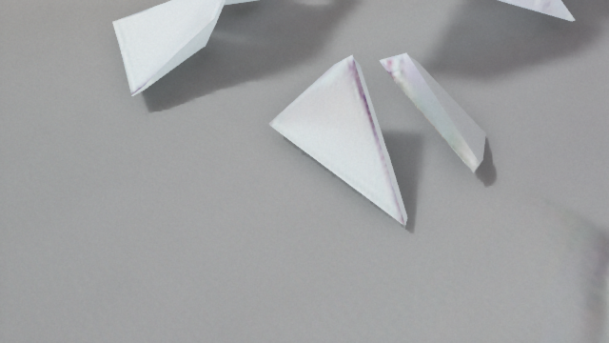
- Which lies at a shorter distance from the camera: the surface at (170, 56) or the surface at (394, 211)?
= surface at (394, 211)
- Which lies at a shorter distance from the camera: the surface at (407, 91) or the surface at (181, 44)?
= surface at (407, 91)
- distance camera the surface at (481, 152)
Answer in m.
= 0.184
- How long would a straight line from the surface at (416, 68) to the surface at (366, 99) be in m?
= 0.018
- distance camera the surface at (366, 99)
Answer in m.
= 0.182
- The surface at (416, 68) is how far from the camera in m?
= 0.188
